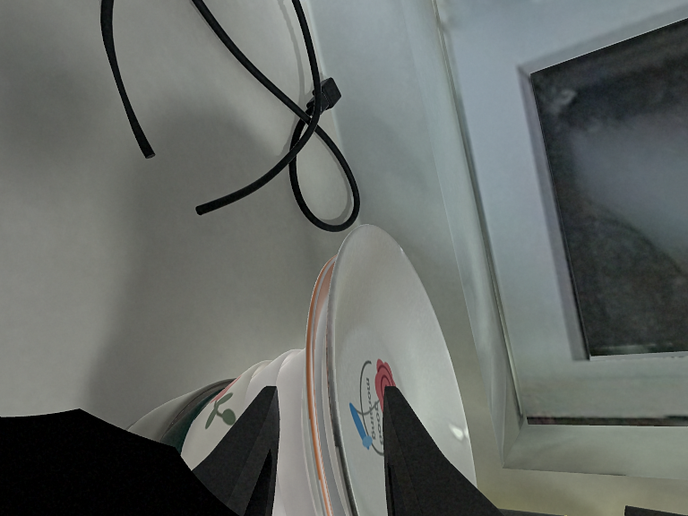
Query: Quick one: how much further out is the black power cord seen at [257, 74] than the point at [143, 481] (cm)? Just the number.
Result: 41.8
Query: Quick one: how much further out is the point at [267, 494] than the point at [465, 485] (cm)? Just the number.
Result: 2.9
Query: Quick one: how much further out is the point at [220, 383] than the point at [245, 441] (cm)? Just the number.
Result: 17.4
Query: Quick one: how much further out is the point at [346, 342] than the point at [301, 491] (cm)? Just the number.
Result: 5.7
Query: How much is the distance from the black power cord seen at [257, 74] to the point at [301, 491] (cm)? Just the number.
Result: 35.4
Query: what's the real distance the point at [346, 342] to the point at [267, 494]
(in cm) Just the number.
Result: 13.7
